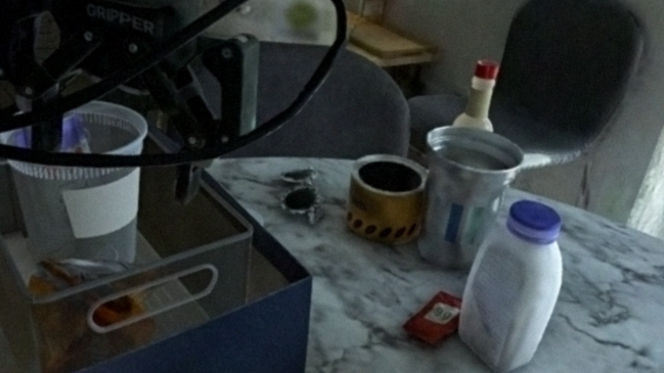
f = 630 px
What's the white bottle at (511, 290)'s width? Use a full sentence.
The breadth of the white bottle at (511, 290) is about 0.068 m.

nearer the camera? the white bottle at (511, 290) or the gold can at (374, 202)
Use a full sentence.
Between the white bottle at (511, 290) and the gold can at (374, 202), the one more in the foreground is the white bottle.

Is the chair at (561, 68) nearer the camera than the small red packet at (431, 324), or is it the reverse? Use a full sentence.
In the comparison between the chair at (561, 68) and the small red packet at (431, 324), the closer to the camera is the small red packet.

Let me know the depth of the grey metal cup at (456, 156). Use a full sentence.
The range from the camera to the grey metal cup at (456, 156) is 0.654 m.

